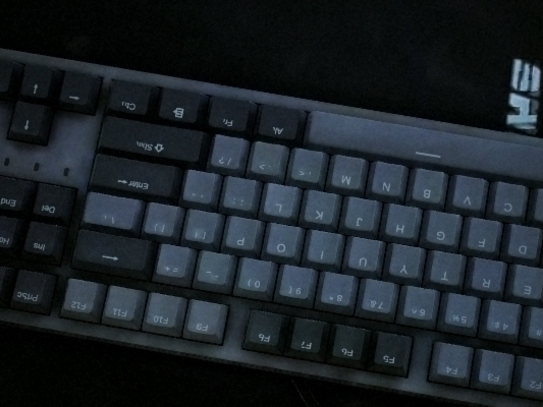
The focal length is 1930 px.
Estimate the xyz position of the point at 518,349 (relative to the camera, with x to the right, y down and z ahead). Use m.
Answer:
(0.113, 0.067, 0.882)

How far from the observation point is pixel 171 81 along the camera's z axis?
92.4 centimetres

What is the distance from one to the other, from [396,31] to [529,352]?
175mm

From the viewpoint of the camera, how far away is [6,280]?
88.5 centimetres

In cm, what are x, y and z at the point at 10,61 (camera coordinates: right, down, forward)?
(-12.4, -6.7, 91.7)

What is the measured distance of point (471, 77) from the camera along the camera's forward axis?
938mm

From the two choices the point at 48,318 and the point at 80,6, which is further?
the point at 80,6

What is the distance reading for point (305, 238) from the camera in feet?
2.973

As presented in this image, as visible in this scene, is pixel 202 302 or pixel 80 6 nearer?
pixel 202 302

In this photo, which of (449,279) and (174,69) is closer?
(449,279)

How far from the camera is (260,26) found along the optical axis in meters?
0.947

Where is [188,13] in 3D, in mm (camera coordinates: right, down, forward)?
(-41, -93, 949)

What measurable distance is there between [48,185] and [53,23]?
9.5 cm

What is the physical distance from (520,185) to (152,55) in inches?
7.55

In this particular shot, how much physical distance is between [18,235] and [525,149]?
0.239 m

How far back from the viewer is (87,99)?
91.1 cm

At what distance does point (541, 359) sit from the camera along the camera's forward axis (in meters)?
0.882

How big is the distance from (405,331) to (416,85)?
0.419 feet

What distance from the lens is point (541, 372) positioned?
2.843 ft

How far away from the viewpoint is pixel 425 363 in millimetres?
880

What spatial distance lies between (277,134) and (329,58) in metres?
0.059
